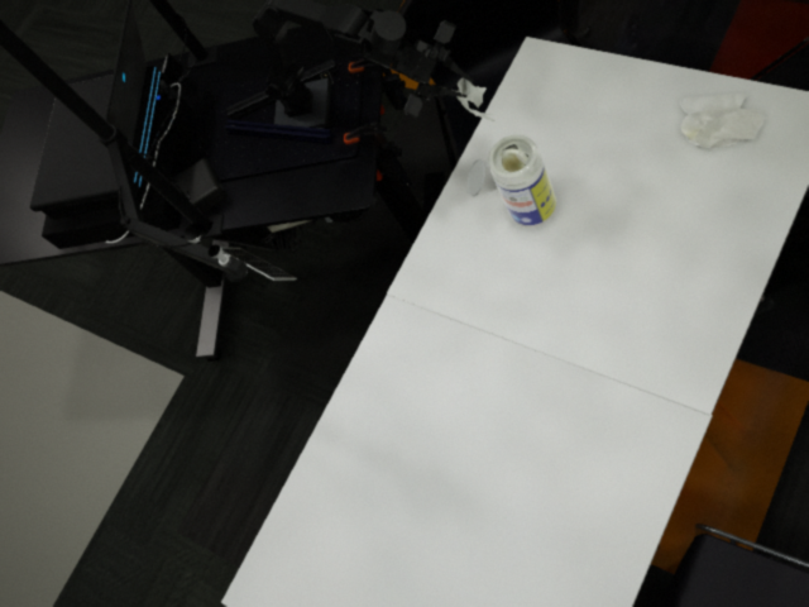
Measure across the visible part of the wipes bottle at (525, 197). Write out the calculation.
True size ≈ 10.9 cm
Endpoints: (505, 206), (552, 186)
Size in pixels = sqrt((552 - 505)^2 + (206 - 186)^2) = 51 px
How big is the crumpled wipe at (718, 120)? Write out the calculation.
True size ≈ 17.3 cm
Endpoints: (681, 124), (764, 117)
Size in pixels = sqrt((764 - 681)^2 + (124 - 117)^2) = 83 px
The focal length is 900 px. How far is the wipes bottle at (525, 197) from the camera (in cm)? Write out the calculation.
Distance from the camera = focal length * true size / size in pixels = 900 * 10.9 / 51 = 192.4 cm
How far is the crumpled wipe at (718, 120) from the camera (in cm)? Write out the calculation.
Distance from the camera = focal length * true size / size in pixels = 900 * 17.3 / 83 = 187.6 cm
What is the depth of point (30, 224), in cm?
243.3
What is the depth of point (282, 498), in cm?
193.5
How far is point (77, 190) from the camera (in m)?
2.17
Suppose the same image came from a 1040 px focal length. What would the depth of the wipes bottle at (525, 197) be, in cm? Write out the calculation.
Distance from the camera = focal length * true size / size in pixels = 1040 * 10.9 / 51 = 222.3 cm
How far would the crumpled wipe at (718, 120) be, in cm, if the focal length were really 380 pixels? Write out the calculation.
Distance from the camera = focal length * true size / size in pixels = 380 * 17.3 / 83 = 79.2 cm
